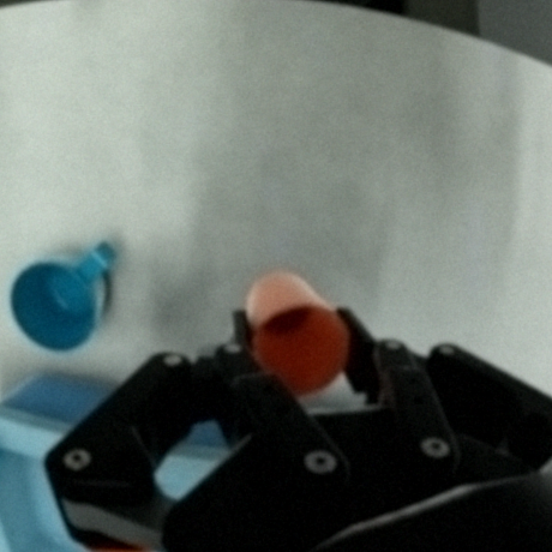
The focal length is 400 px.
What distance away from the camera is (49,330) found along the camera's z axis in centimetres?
21.5

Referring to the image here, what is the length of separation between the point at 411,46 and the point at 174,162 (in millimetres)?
174

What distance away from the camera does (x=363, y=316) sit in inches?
10.73

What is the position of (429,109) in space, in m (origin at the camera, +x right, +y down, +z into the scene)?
(0.105, -0.109, 0.237)

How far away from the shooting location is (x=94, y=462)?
68 mm

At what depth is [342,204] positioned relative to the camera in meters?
0.25

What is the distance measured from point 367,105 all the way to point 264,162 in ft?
0.25

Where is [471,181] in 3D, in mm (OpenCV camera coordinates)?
(141, -65, 255)

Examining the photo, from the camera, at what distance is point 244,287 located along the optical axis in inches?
10.00

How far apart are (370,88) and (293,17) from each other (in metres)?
0.07

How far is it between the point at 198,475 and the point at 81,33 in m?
0.27

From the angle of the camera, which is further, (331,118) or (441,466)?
(331,118)

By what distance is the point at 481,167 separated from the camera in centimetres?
25.4

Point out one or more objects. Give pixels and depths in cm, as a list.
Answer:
- blue cup (54, 298): 23.3 cm

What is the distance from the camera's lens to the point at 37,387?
226mm

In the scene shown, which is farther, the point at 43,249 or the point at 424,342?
the point at 424,342

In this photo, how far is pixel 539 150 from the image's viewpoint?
257 millimetres

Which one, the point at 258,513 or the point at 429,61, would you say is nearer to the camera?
the point at 258,513
